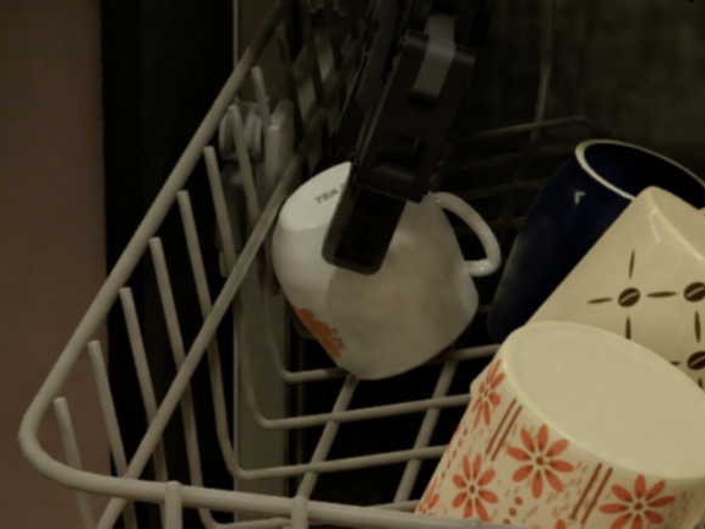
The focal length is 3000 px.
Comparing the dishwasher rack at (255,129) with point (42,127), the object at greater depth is point (42,127).
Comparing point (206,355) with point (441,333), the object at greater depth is point (206,355).
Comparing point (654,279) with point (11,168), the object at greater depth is point (11,168).
